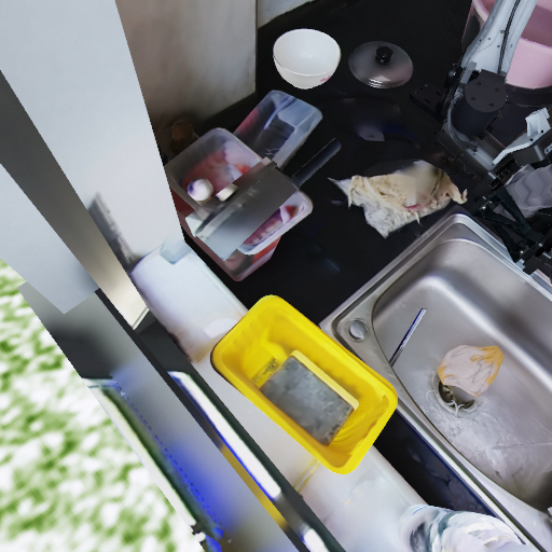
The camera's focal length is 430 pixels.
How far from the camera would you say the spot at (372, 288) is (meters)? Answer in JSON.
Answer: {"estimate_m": 0.813}
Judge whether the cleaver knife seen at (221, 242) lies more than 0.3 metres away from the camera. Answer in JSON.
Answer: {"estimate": true}
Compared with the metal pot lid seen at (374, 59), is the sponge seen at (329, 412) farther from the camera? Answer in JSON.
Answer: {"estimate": false}
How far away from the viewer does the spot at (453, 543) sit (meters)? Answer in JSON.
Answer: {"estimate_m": 0.374}
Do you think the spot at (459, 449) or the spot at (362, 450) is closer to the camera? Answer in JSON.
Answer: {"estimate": "spot at (362, 450)"}
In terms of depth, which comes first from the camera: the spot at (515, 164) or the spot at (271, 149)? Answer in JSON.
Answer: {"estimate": "spot at (515, 164)"}
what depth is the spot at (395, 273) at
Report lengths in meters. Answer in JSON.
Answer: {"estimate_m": 0.836}
